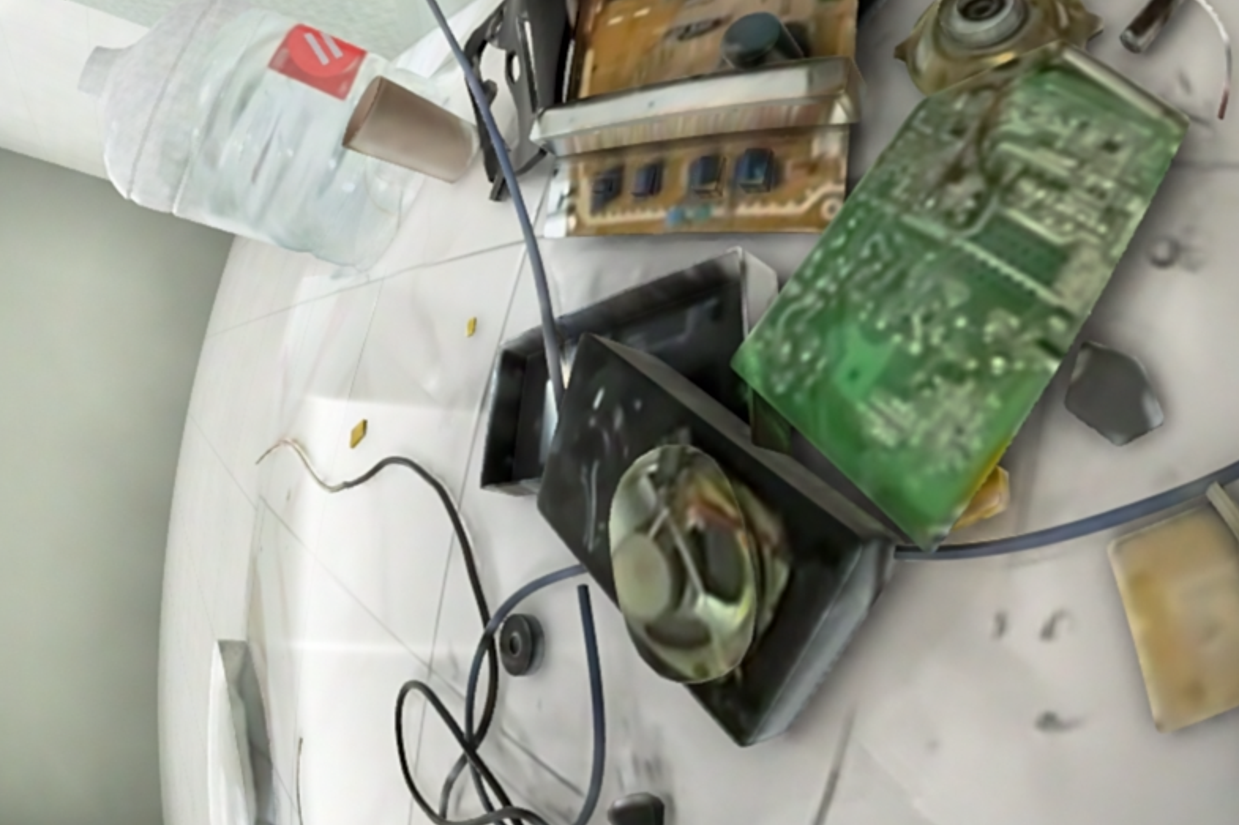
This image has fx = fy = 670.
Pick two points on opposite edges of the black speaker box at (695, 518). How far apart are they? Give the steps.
True size ≈ 8.0 cm
Edges: (623, 616), (751, 443)
Size in pixels = √((751 - 623)² + (616 - 443)²) = 215 px
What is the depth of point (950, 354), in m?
0.214
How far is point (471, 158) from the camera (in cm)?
57.4
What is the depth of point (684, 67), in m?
0.320
